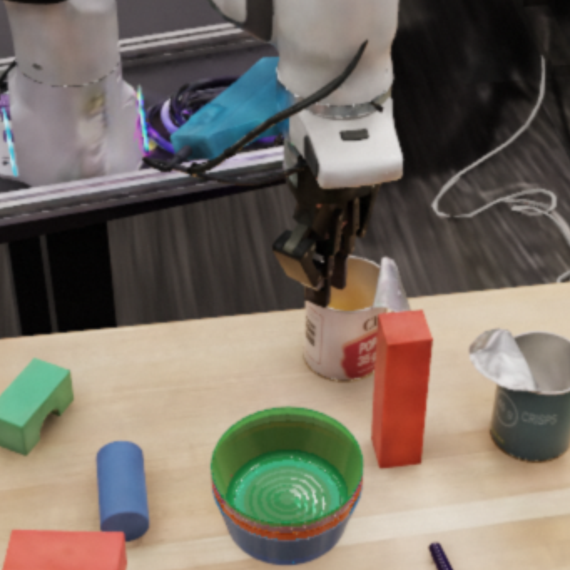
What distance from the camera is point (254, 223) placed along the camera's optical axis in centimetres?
303.1

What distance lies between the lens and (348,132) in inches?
40.43

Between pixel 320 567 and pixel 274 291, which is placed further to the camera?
pixel 274 291

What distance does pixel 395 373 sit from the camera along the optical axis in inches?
43.93

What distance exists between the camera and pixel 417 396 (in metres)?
1.14

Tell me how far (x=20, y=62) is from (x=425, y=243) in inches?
62.46

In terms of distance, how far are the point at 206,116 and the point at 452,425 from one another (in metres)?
0.36

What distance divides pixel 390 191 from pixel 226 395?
1.91 m

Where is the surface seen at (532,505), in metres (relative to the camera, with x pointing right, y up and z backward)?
(0.208, -0.186, -1.162)

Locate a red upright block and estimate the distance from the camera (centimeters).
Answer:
(402,335), 110.0 centimeters

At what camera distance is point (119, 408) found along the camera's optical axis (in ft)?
4.08

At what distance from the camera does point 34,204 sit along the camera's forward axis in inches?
60.66

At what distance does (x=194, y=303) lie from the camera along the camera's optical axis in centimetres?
284.1

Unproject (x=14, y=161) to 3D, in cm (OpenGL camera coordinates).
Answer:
(-29.8, 13.7, -158.8)

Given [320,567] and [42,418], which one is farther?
[42,418]

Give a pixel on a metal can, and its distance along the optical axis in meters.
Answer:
(554, 373), 1.220 meters

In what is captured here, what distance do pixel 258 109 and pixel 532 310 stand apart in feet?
1.30

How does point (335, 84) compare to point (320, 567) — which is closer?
point (335, 84)

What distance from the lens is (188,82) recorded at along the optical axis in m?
1.75
